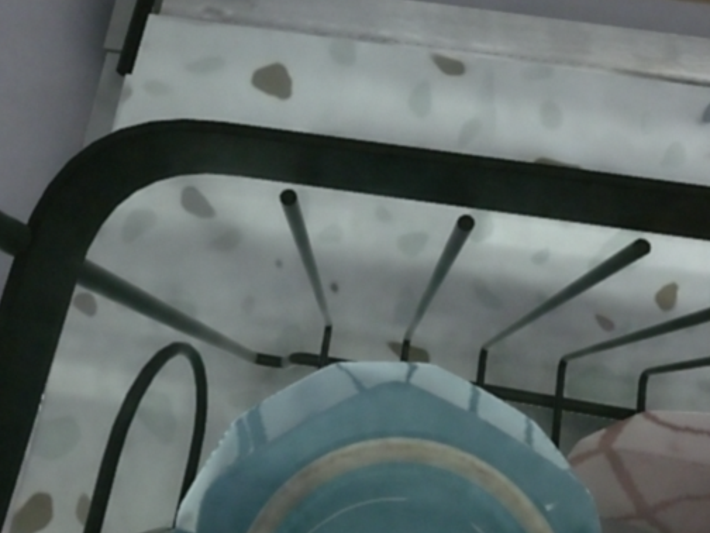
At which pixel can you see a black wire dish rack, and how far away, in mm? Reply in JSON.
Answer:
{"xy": [2, 444], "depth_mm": 84}

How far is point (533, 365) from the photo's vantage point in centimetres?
23.6

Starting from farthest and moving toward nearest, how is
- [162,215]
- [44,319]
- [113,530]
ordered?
[162,215], [113,530], [44,319]

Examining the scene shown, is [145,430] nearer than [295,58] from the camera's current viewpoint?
Yes

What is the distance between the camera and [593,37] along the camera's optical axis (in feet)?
0.950

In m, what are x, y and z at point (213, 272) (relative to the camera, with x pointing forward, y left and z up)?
(0.243, 0.054, -0.002)

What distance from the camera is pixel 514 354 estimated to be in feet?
0.777

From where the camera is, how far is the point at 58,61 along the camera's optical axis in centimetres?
25.6

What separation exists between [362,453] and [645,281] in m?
0.192

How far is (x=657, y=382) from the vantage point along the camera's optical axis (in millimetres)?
235

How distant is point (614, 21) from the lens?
11.34 inches

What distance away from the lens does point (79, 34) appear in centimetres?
26.9

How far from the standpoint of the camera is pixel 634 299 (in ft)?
0.796

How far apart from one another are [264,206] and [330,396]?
0.523 feet

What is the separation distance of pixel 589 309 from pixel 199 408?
151mm

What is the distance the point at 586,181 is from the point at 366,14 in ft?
0.757

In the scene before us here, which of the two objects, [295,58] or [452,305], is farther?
[295,58]

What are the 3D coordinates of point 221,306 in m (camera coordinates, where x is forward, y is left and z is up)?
(0.240, 0.050, -0.015)
